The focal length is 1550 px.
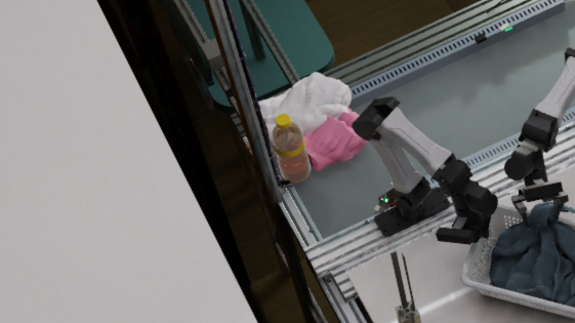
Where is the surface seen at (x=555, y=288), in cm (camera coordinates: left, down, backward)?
(-67.0, 31.8, -387.1)

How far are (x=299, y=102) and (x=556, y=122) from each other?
83.0 centimetres

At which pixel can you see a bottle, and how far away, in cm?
[294,170], 420.2 cm

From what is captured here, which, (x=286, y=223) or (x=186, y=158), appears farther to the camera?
(x=186, y=158)

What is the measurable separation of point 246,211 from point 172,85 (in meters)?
1.114

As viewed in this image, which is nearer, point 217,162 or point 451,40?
point 451,40

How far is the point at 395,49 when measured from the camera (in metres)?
4.479

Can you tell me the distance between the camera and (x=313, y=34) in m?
4.992

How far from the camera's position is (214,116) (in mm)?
5442

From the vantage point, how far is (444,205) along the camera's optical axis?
4121 millimetres

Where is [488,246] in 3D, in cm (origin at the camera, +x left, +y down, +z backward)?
(-51.8, 22.0, -399.0)

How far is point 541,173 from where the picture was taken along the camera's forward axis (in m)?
3.750

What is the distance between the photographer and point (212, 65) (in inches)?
161.22

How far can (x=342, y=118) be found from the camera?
4.290m

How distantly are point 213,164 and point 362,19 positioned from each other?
0.784 metres

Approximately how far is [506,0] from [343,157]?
2.344 ft

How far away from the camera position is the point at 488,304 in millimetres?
3950

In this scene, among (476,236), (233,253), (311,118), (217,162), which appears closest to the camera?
(476,236)
